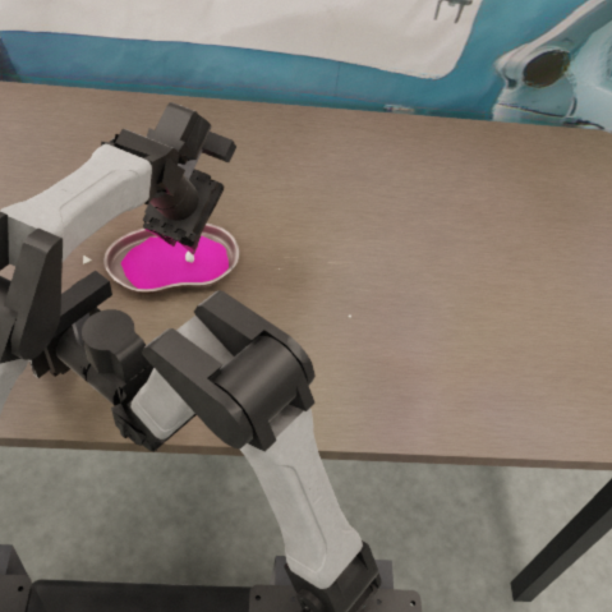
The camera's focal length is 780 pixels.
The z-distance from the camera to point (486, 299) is 1.20 m.
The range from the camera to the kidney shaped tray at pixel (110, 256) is 1.16 m.
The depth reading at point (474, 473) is 1.85 m.
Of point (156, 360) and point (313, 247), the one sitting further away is point (313, 247).
